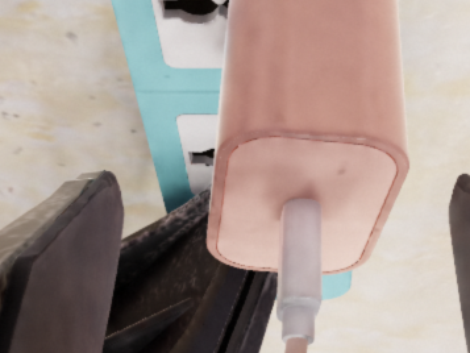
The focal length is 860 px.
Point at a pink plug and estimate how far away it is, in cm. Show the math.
Position in the image: (283, 170)
Edges: (217, 126), (407, 143)
Apparent span = sqrt((407 - 217)^2 + (143 - 126)^2) = 191 px
True span ≈ 2.7 cm
Distance = focal length * true span / apparent span = 860 * 2.7 / 191 = 12.2 cm
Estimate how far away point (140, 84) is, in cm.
17.7
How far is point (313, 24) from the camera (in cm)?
12.7
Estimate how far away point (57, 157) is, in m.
0.26
